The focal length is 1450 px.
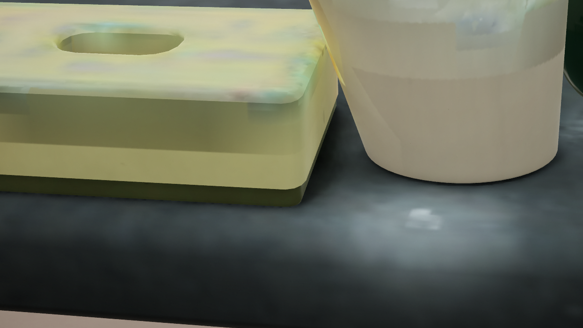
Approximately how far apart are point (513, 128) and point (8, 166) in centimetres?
13.4

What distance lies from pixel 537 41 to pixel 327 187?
0.221ft

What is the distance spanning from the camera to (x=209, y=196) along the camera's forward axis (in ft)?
1.243

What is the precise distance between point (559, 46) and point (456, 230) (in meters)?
0.058

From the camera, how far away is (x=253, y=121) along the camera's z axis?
1.201 feet

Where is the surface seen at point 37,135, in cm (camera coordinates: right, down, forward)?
(-6.7, -0.7, 38.1)

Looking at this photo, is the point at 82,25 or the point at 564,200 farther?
the point at 82,25

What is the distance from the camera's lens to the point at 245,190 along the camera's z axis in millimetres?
376

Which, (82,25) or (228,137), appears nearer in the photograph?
(228,137)

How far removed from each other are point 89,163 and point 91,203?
0.035ft

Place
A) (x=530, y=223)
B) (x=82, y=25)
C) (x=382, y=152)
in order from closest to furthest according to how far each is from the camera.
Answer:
(x=530, y=223)
(x=382, y=152)
(x=82, y=25)

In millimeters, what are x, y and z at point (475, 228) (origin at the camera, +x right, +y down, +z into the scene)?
(46, 16, 359)

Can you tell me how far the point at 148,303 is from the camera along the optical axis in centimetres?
38.0

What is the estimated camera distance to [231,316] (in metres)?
0.376

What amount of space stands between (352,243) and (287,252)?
0.017 meters

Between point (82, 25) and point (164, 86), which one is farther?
point (82, 25)

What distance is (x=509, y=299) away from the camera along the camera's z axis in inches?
14.02

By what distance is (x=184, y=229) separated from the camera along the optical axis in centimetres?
37.1

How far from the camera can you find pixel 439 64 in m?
0.362

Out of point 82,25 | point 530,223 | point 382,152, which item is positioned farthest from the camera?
point 82,25

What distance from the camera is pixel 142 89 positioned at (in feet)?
1.225

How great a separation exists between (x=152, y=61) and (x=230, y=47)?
23mm

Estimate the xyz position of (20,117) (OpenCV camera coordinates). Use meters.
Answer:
(-0.071, -0.012, 0.380)
